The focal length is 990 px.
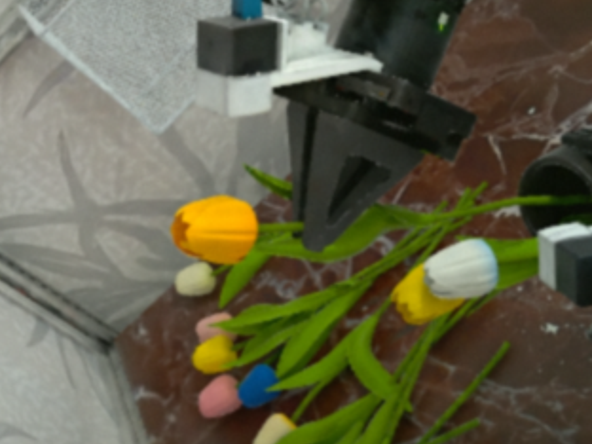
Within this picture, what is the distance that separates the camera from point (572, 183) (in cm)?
72.3

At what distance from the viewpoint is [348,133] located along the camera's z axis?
1.701ft

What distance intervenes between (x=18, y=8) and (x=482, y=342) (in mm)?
554

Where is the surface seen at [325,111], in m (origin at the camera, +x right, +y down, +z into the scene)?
(0.015, -0.059, 0.524)

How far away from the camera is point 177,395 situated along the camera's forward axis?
108.5 centimetres

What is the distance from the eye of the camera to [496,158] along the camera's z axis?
3.250 feet

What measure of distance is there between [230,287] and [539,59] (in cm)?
40.4

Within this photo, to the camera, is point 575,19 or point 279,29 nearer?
point 279,29

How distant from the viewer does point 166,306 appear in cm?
118.2

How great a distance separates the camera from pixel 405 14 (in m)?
0.519

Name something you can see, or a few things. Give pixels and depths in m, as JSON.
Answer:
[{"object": "mesh basket", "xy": [171, 120], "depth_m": 1.010}, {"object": "yellow tulip", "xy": [420, 300], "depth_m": 0.632}]

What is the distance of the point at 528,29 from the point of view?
105.9cm

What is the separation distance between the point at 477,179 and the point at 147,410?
0.438m

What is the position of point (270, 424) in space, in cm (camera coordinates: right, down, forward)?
(-2.5, 18.6, 93.0)

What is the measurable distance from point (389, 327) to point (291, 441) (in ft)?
0.473

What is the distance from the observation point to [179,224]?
51.3cm
